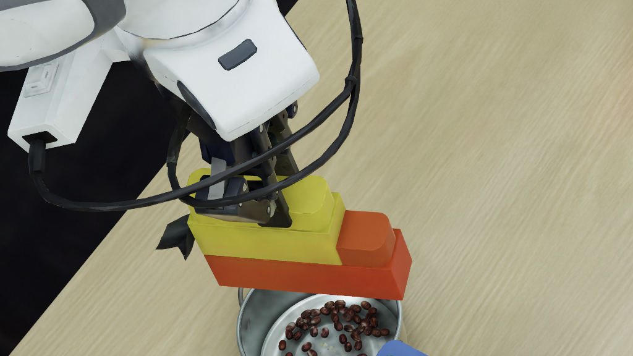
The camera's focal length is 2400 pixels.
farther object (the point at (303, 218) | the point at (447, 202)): the point at (447, 202)
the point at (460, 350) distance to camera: 1.7 m
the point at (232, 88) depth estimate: 1.3 m
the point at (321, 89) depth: 1.9 m
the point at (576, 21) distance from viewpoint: 1.9 m
